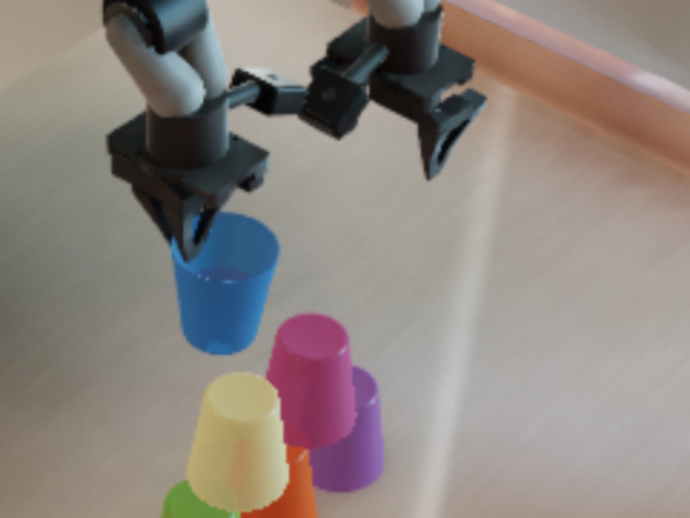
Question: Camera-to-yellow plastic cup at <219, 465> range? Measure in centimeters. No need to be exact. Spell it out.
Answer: one hundred fifty-two centimetres

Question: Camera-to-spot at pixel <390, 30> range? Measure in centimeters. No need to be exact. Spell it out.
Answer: one hundred fifty-seven centimetres

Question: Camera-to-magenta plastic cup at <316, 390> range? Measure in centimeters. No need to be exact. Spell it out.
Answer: one hundred fifty-six centimetres

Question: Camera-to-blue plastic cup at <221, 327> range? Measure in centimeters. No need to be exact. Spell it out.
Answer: one hundred forty-eight centimetres

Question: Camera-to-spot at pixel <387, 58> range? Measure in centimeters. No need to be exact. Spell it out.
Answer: one hundred fifty-nine centimetres

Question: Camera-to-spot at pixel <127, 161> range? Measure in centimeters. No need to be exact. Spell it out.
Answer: one hundred forty-four centimetres

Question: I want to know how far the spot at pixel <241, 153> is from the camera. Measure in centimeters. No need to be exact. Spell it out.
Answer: one hundred forty-three centimetres

